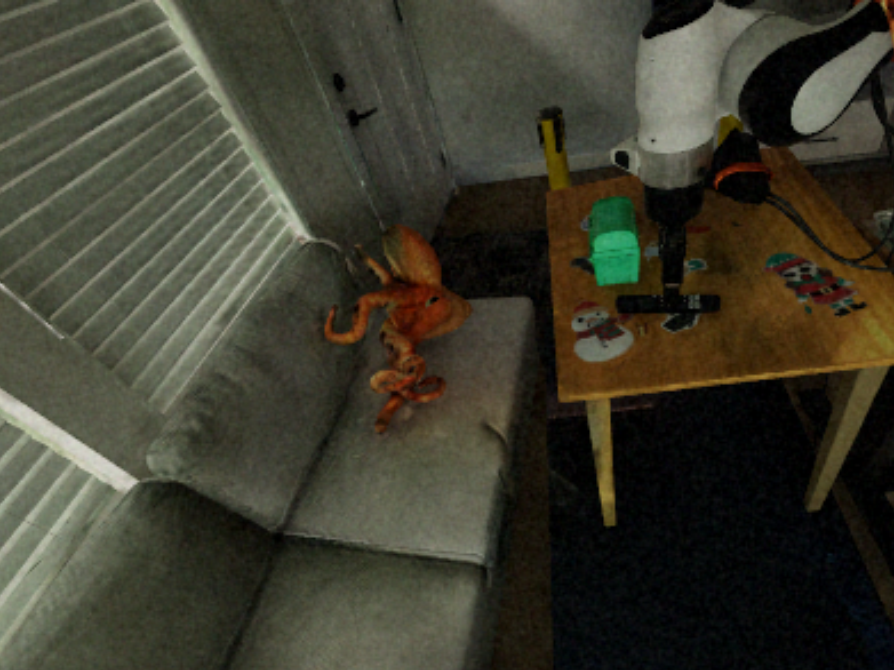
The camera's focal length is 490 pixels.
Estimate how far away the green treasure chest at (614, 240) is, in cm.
85.0
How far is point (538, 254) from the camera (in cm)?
253.1
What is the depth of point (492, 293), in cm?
240.7
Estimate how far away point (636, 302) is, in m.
0.791
